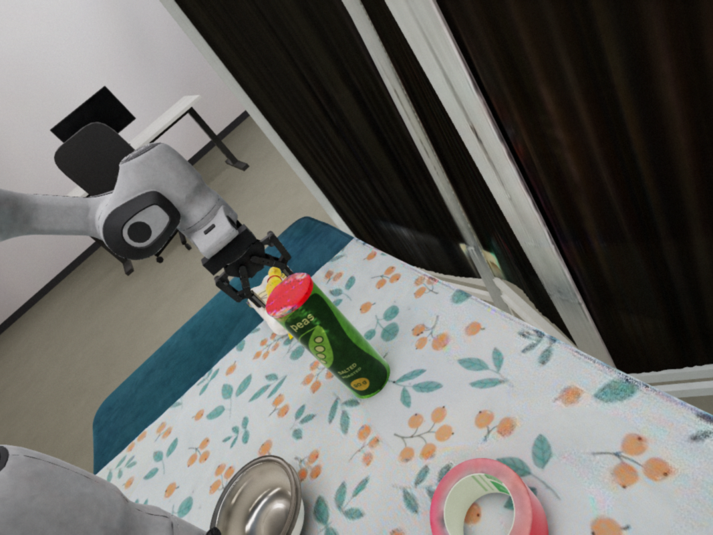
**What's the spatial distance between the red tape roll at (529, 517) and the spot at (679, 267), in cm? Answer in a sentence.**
They're about 55 centimetres apart.

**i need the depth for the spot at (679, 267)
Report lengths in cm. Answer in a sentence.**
The camera is 75 centimetres from the spot at (679, 267).

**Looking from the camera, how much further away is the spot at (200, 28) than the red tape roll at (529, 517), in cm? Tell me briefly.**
88 centimetres.

